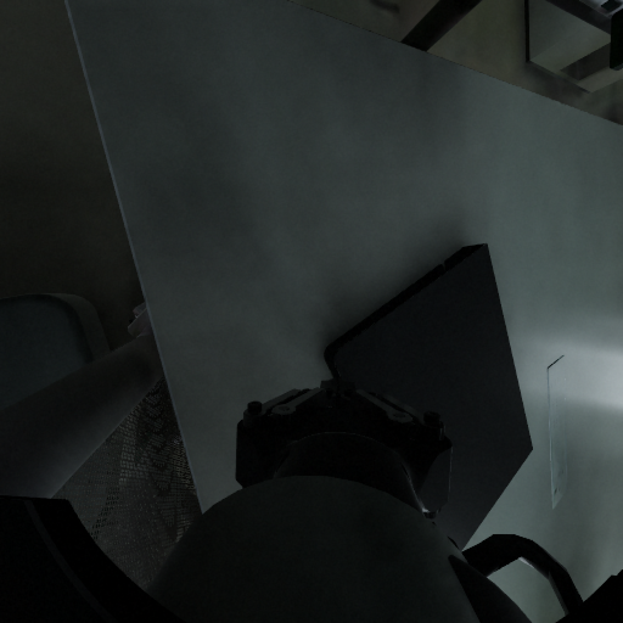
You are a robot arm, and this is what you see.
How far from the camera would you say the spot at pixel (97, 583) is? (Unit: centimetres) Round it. 1 cm
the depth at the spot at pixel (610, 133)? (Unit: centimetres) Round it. 59 cm
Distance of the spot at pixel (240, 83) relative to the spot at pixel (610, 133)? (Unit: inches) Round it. 34 in
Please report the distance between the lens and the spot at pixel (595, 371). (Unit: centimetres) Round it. 62 cm
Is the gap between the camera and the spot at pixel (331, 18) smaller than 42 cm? yep
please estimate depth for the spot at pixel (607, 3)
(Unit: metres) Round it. 0.18 m
